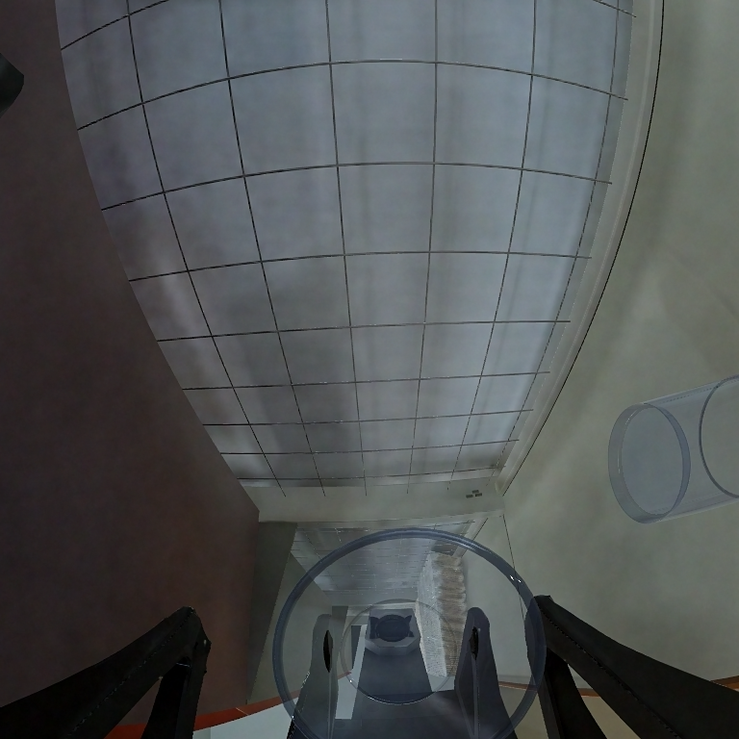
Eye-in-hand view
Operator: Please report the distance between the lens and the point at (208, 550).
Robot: 331 mm
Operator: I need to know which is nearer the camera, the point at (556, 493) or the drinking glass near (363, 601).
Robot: The drinking glass near (363, 601)
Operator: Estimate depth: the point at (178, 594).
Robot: 255 mm
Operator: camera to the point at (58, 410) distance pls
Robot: 157 mm
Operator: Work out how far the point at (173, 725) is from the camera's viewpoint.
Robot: 50 mm
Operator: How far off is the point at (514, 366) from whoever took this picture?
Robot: 400 mm
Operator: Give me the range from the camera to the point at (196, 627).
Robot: 75 mm
